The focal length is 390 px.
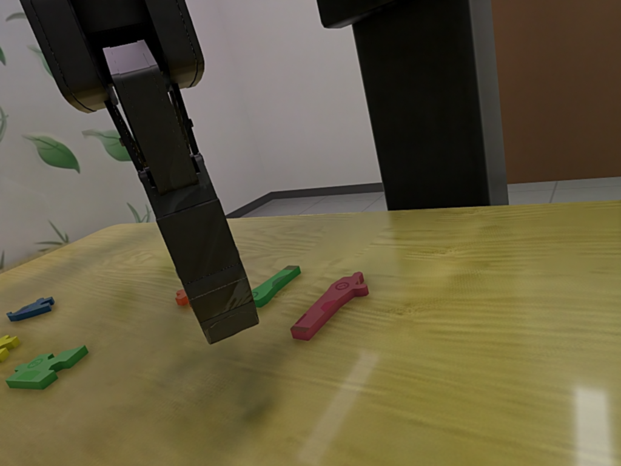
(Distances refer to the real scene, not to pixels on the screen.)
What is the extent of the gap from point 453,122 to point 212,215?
1.412 feet

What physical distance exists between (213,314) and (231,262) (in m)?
0.026

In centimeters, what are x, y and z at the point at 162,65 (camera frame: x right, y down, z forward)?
(-6.4, -7.2, 16.9)

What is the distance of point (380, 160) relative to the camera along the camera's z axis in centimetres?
57.7

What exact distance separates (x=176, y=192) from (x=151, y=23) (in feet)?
0.210

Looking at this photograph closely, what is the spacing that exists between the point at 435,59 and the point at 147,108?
1.439 ft

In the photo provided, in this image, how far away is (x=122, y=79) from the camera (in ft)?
0.429

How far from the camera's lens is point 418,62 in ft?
1.621

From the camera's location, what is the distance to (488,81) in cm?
52.9

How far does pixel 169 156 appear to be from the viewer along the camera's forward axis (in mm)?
146

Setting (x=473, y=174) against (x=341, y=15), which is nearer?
(x=341, y=15)

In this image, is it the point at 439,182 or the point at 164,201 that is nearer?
the point at 164,201

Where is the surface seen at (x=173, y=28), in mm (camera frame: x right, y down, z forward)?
(-51, -76, 146)

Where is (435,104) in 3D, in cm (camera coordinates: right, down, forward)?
(16.1, -16.5, 50.3)

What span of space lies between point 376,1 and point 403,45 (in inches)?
2.61

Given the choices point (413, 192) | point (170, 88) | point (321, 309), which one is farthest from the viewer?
point (413, 192)

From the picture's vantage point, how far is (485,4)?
20.49 inches

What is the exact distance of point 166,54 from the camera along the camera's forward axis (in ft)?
0.483

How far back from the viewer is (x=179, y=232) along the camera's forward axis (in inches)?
6.03

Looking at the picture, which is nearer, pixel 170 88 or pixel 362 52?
pixel 170 88

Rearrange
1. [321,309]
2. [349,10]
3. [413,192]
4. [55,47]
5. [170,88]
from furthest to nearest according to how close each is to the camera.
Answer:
[413,192]
[349,10]
[321,309]
[170,88]
[55,47]

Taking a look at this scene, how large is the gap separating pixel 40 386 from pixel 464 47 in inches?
20.86

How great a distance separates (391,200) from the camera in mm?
592
